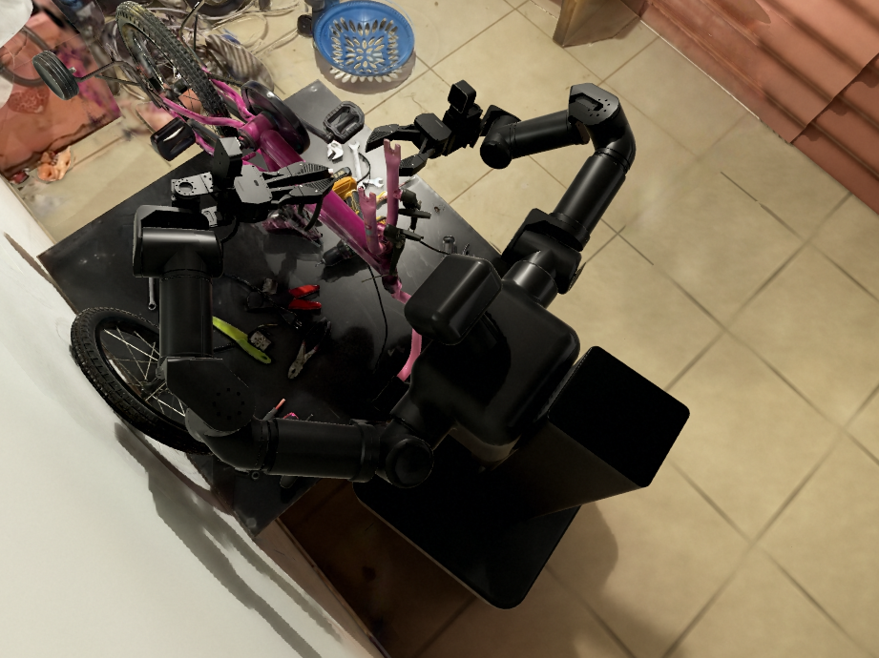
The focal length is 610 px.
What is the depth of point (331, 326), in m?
1.516
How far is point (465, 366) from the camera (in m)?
1.024
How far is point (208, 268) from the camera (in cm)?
94.5
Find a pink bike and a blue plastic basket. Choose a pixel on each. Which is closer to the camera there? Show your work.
Pink bike: at (266, 112), depth ≈ 128.0 cm
Blue plastic basket: at (379, 10), depth ≈ 278.1 cm
Compare the depths: 128.0 < 278.1
Closer: pink bike
